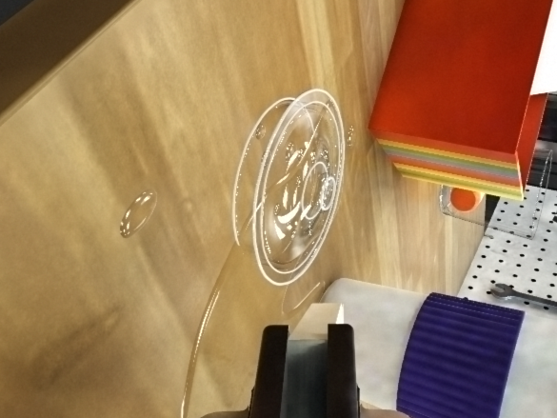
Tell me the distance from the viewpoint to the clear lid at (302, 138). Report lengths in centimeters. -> Approximately 29.9 centimeters.
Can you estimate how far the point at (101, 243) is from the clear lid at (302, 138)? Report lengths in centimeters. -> Approximately 11.4 centimeters.
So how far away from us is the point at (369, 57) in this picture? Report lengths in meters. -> Approximately 0.397 meters.
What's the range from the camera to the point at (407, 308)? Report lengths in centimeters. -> Approximately 38.6 centimeters.
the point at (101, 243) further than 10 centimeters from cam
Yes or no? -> Yes.
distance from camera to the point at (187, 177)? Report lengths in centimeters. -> Approximately 25.2 centimeters.
